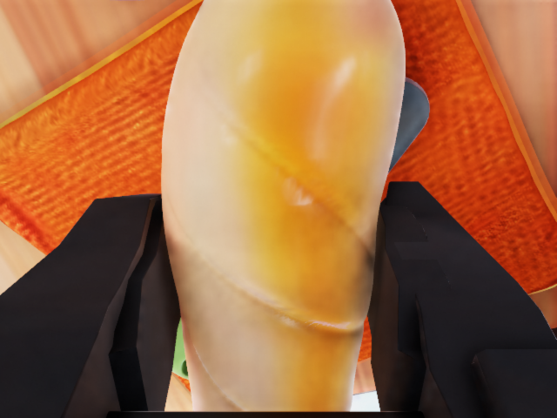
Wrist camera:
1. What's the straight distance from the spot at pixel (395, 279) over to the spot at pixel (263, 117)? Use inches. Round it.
1 inch
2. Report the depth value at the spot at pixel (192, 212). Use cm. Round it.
8 centimetres
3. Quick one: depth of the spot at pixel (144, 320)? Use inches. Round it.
3 inches
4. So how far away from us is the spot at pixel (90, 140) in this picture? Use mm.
127 millimetres
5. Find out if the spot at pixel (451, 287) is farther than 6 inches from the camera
no
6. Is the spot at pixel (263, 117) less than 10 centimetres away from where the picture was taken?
yes
